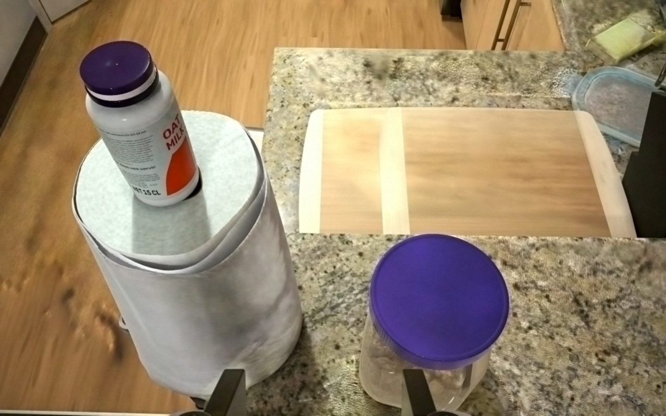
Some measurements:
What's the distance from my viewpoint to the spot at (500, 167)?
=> 84.2 centimetres
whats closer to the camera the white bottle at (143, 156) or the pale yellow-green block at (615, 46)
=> the white bottle
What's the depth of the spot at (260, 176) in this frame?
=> 39.6 centimetres
